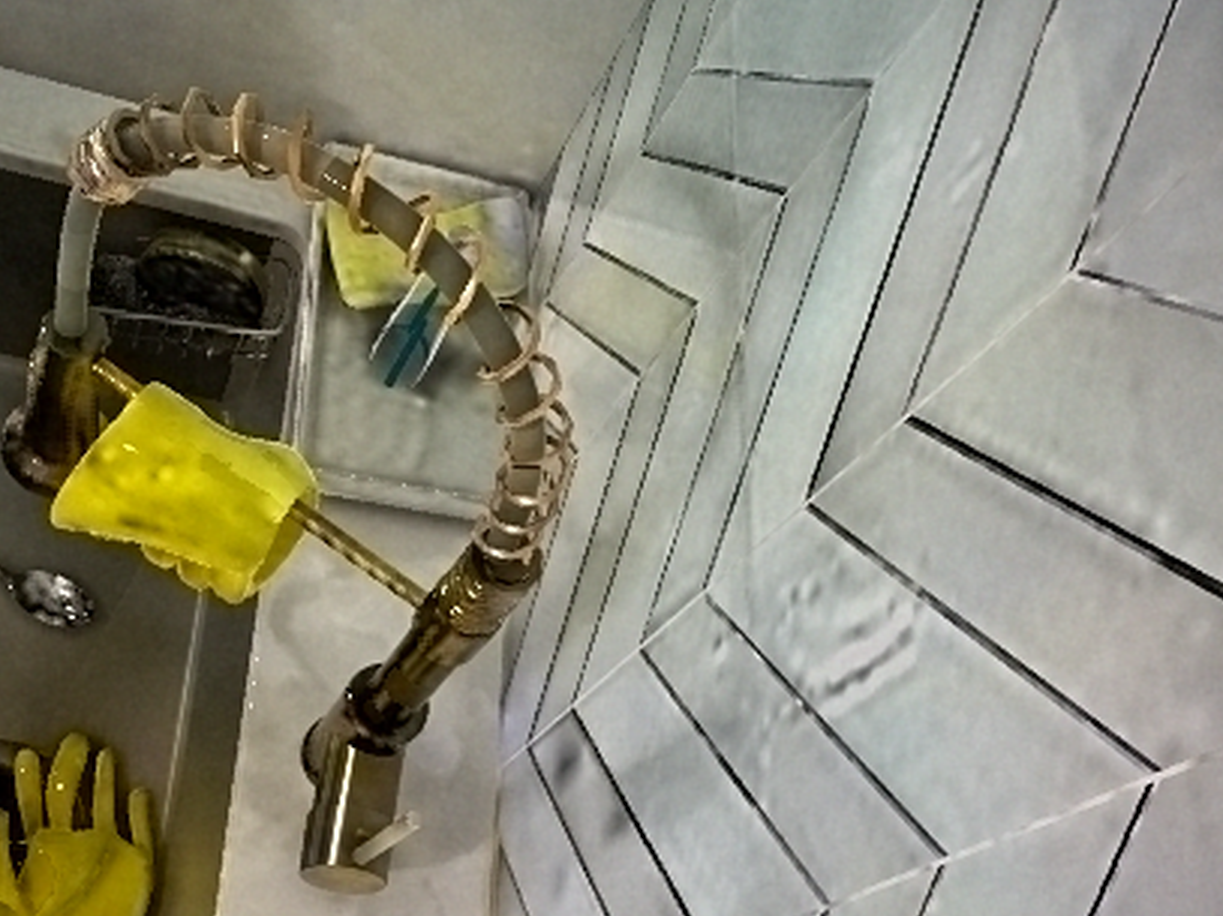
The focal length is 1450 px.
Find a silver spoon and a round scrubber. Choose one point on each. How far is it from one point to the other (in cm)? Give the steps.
Silver spoon: pixel (64, 599), depth ≈ 103.1 cm
Round scrubber: pixel (196, 259), depth ≈ 91.0 cm
Offset across the image ≈ 24.8 cm
Depth offset = 103.1 - 91.0 = 12.1 cm
Straight-line distance = √(offset across the image² + depth offset²) = √(24.8² + 12.1²) = 27.6 cm
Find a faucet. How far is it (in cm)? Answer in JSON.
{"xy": [443, 638], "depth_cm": 61.1}
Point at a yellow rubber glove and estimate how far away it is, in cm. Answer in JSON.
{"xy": [223, 518], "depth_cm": 62.2}
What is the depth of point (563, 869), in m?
0.704
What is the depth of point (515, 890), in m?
0.765
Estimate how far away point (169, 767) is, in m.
1.001
